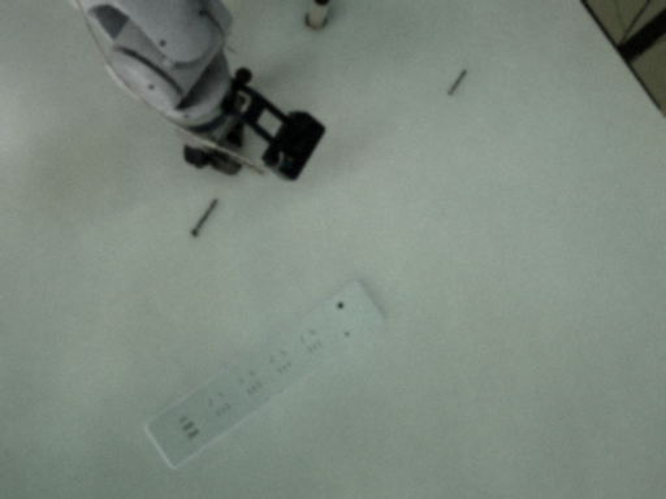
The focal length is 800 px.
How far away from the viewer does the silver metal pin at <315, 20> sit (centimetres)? Approx. 96.9 cm
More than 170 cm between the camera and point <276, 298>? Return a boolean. False
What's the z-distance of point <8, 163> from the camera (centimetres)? Approx. 92.0 cm
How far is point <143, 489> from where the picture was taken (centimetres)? Approx. 89.1 cm
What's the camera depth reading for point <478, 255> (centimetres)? Approx. 98.0 cm
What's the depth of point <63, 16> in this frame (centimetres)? Approx. 95.2 cm
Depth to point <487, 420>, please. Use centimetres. Approx. 95.3 cm
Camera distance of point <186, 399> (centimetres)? Approx. 90.7 cm
